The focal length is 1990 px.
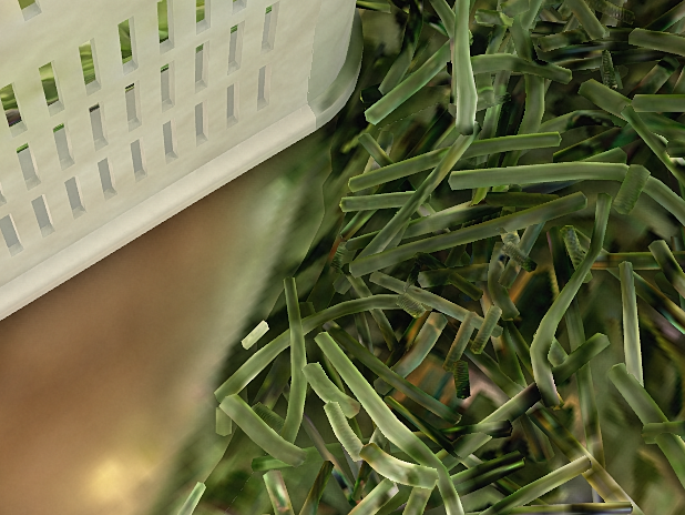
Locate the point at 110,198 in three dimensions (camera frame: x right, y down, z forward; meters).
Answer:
(-0.069, -0.018, 0.595)

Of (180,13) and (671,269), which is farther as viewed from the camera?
(671,269)

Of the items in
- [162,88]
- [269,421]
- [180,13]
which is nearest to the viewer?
[180,13]

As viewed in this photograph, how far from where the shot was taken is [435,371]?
1.912 feet

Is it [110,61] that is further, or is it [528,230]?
[528,230]

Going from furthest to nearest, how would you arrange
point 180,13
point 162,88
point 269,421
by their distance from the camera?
point 162,88, point 269,421, point 180,13

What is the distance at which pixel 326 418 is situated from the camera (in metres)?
0.589

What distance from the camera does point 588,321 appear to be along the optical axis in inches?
22.95

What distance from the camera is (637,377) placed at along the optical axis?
1.866 feet

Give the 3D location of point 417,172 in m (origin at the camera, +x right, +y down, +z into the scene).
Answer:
(0.023, -0.026, 0.616)

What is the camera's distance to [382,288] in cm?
60.2

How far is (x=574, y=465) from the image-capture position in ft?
1.797

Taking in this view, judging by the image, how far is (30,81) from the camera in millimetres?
481

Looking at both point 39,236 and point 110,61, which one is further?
point 39,236

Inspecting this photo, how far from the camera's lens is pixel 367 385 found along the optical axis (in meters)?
0.570

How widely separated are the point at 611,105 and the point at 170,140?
137 mm

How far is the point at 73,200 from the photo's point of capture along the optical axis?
0.617m

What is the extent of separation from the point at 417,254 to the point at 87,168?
100 millimetres

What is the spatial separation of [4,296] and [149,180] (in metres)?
0.057

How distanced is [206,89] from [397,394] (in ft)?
0.344

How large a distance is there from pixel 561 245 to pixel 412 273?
0.045 metres

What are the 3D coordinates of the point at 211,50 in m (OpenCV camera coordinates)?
(-0.035, -0.055, 0.534)

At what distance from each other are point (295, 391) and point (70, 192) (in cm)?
9.9
